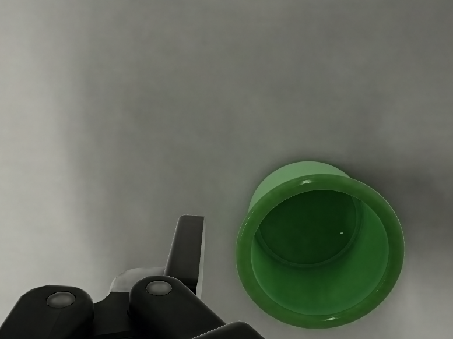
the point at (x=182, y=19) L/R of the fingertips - left
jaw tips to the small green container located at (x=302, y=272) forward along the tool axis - 4.4 centimeters
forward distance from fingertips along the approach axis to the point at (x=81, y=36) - 5.4 centimeters
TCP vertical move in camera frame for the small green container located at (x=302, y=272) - down
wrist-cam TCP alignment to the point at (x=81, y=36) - left by 8.2 centimeters and up by 5.3 centimeters
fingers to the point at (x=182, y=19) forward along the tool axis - 5.4 centimeters
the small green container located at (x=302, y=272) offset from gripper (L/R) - left by 0.1 centimeters
